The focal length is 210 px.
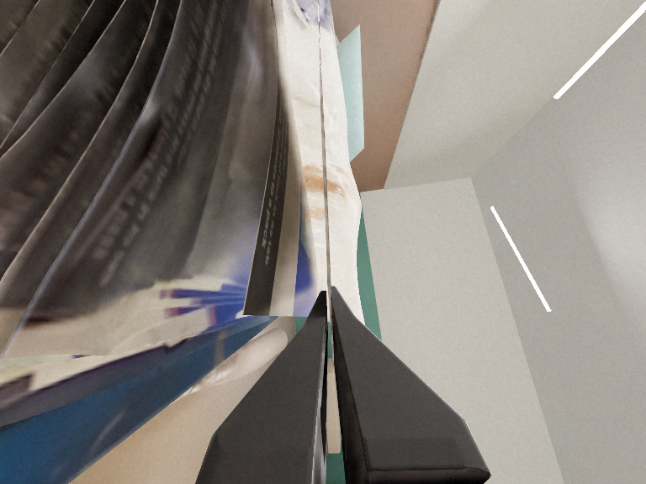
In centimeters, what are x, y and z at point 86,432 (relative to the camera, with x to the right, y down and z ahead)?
(-11.9, 9.6, 10.3)

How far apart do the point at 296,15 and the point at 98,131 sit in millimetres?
875

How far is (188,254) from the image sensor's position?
0.129m

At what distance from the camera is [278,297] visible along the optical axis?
0.117 meters

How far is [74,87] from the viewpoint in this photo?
7.0cm

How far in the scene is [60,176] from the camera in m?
0.068

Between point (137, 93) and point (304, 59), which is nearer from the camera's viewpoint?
point (137, 93)

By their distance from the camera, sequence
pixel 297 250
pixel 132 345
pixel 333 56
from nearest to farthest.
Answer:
pixel 132 345 < pixel 297 250 < pixel 333 56

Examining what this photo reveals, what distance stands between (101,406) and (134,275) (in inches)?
3.70

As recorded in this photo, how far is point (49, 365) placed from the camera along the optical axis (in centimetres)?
8.5

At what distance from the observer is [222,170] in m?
0.140

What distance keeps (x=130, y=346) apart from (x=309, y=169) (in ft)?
1.692

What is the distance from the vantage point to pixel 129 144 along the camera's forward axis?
0.206ft

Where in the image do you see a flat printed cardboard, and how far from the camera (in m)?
(294, 281), 0.157 m

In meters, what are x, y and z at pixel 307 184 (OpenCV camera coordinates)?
(-0.041, -0.152, 0.541)

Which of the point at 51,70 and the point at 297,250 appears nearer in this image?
the point at 51,70

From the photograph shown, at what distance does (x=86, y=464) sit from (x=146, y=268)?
0.350ft

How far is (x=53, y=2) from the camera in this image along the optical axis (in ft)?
0.262
